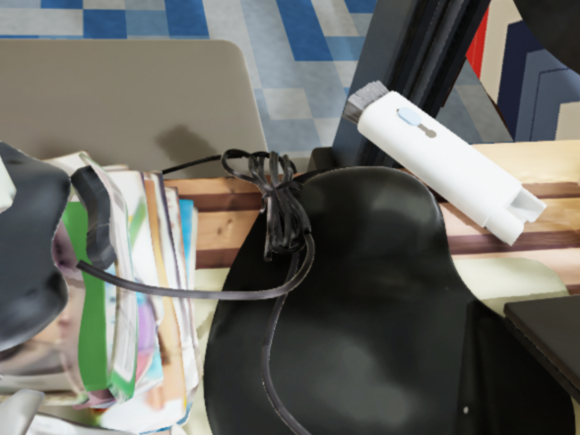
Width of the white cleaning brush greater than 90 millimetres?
No.
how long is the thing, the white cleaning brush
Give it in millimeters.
137
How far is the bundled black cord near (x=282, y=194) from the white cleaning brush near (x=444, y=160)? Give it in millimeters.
109
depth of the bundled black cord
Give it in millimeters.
349
